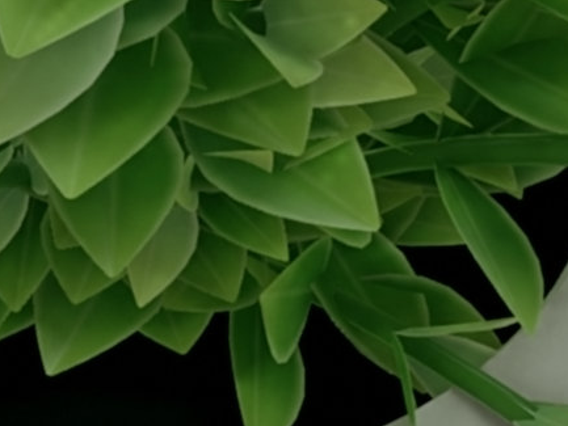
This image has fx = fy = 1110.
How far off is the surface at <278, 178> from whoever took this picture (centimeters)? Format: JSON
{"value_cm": 6.6}
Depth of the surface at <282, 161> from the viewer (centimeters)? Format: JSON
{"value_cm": 6.7}
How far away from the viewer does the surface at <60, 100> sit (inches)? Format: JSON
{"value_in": 1.5}
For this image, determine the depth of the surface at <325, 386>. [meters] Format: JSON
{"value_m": 0.091}
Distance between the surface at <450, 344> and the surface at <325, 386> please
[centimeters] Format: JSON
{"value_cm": 1.3}
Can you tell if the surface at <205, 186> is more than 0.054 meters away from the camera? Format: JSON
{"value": true}
